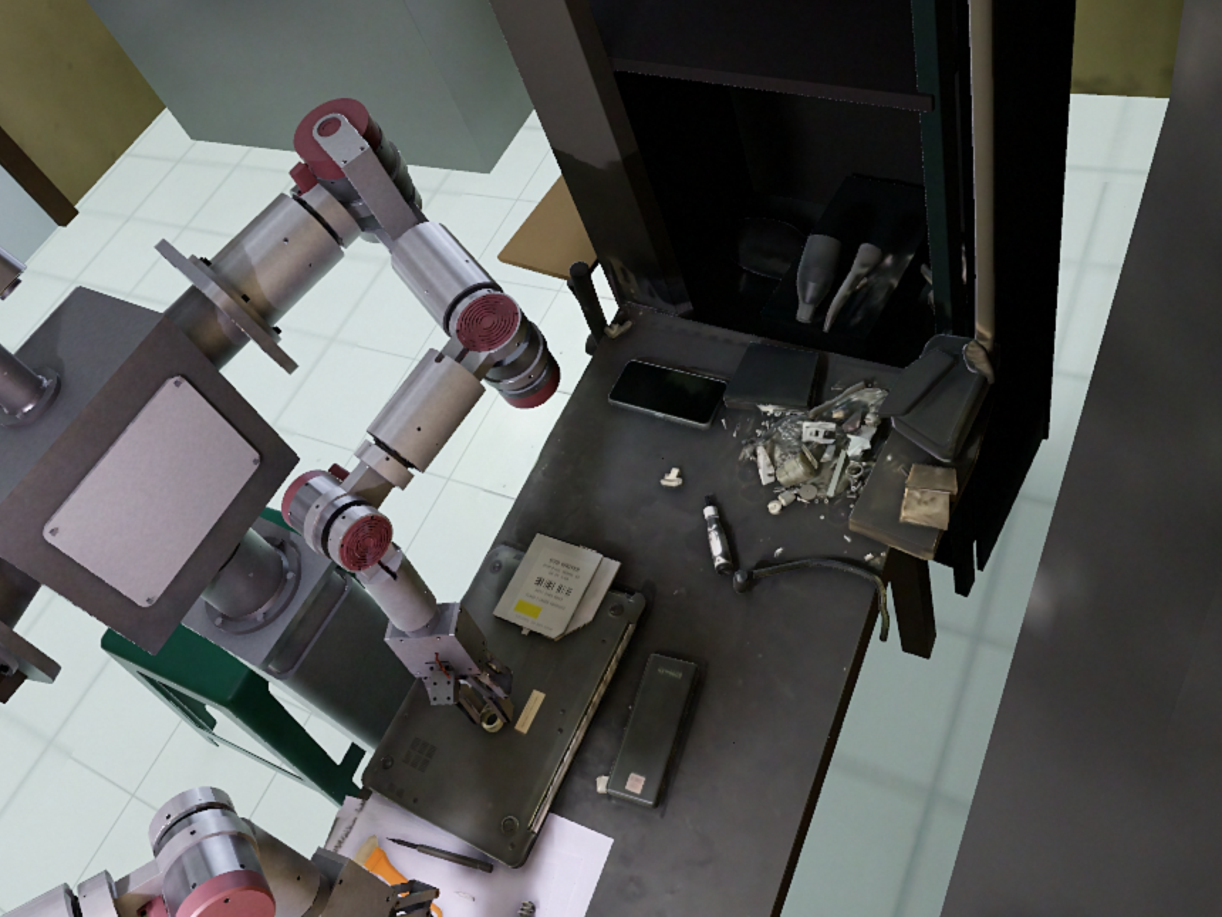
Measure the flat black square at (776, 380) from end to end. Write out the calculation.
True span: about 11.4 cm
Endpoints: (734, 373), (816, 387)
Span in pixels = sqrt((816 - 734)^2 + (387 - 373)^2) = 83 px
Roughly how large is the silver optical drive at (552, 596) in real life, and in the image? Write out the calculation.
True span: about 12.5 cm
Endpoints: (535, 632), (578, 545)
Span in pixels = sqrt((578 - 535)^2 + (632 - 545)^2) = 97 px
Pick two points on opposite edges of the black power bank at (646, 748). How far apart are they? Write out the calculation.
True span: about 16.8 cm
Endpoints: (630, 801), (674, 658)
Span in pixels = sqrt((674 - 630)^2 + (801 - 658)^2) = 150 px
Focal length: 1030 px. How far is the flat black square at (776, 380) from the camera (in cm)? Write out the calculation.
Distance = focal length * true span / span in pixels = 1030 * 11.4 / 83 = 141.5 cm
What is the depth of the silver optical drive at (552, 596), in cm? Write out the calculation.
Distance = focal length * true span / span in pixels = 1030 * 12.5 / 97 = 132.7 cm
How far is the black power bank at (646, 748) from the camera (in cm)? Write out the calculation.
Distance = focal length * true span / span in pixels = 1030 * 16.8 / 150 = 115.4 cm
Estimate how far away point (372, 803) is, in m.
1.25
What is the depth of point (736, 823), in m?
1.11
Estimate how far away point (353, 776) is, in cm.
201.5
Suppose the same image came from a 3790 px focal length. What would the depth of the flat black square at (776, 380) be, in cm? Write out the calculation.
Distance = focal length * true span / span in pixels = 3790 * 11.4 / 83 = 520.6 cm
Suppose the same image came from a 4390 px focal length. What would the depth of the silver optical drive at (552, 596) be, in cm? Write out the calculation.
Distance = focal length * true span / span in pixels = 4390 * 12.5 / 97 = 565.7 cm
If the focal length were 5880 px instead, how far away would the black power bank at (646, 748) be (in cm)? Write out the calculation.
Distance = focal length * true span / span in pixels = 5880 * 16.8 / 150 = 658.6 cm
